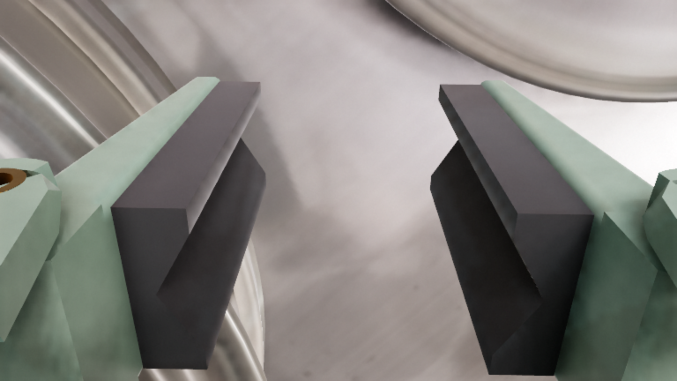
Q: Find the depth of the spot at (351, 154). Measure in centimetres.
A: 21.8 cm
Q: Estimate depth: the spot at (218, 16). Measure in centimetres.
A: 18.5 cm
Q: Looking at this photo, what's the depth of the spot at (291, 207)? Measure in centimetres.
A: 22.2 cm
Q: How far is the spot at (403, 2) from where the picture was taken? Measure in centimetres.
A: 16.8 cm
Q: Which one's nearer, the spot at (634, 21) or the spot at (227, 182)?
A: The spot at (227, 182)
